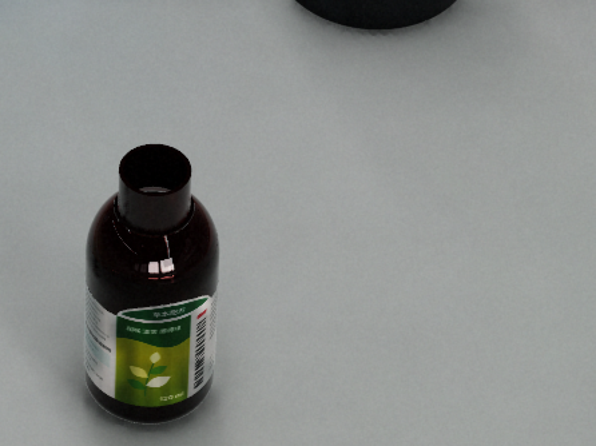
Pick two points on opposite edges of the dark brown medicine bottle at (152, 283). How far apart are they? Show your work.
Physical span: about 4.8 cm
Edge pixels: (84, 281), (219, 286)
Span in the image = sqrt((219 - 84)^2 + (286 - 281)^2) = 135 px
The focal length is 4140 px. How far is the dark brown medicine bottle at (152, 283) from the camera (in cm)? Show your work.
Distance = focal length * physical span / span in the image = 4140 * 4.8 / 135 = 147.2 cm
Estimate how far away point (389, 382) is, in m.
1.542
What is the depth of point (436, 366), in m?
1.547
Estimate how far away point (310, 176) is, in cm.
161.0
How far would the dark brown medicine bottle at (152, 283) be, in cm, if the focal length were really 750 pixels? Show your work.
Distance = focal length * physical span / span in the image = 750 * 4.8 / 135 = 26.7 cm
